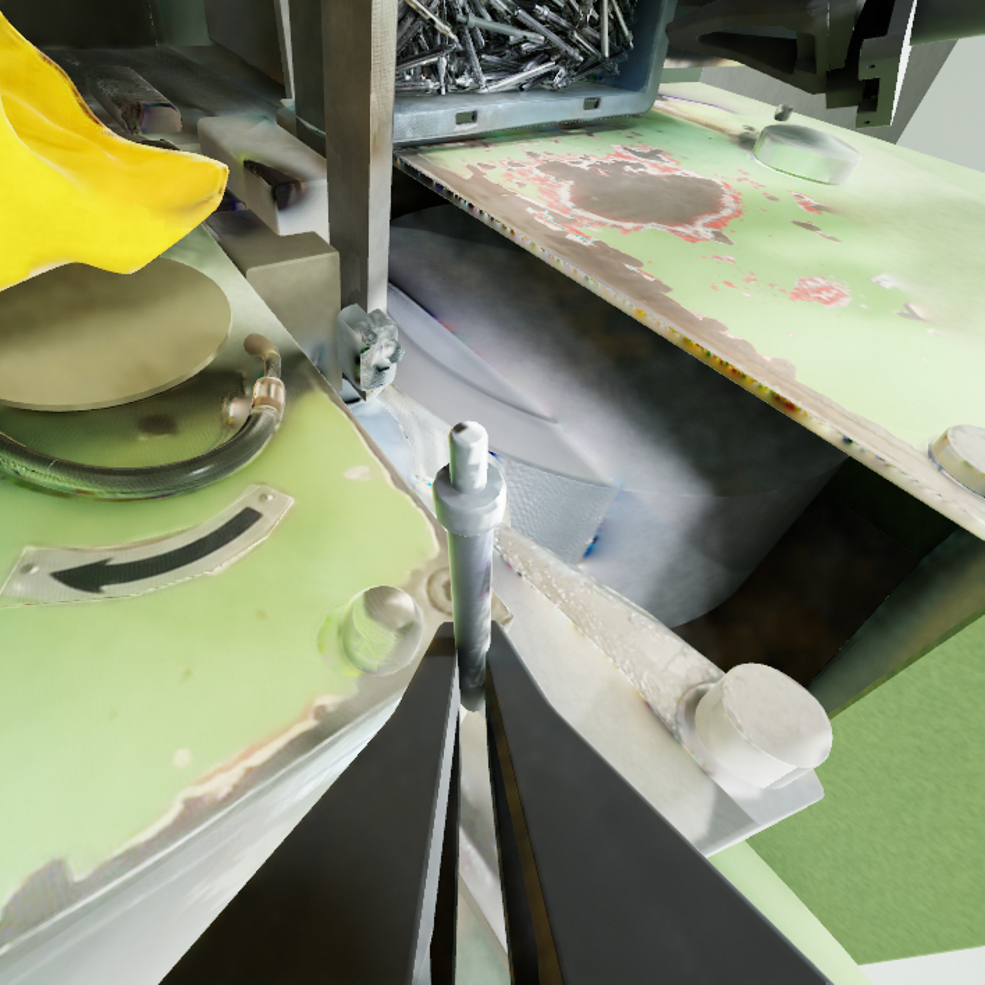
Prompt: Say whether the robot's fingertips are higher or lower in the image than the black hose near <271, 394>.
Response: lower

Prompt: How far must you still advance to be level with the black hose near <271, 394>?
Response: approx. 103 mm

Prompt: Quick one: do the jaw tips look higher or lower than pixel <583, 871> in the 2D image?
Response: higher

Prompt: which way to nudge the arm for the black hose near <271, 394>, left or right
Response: left

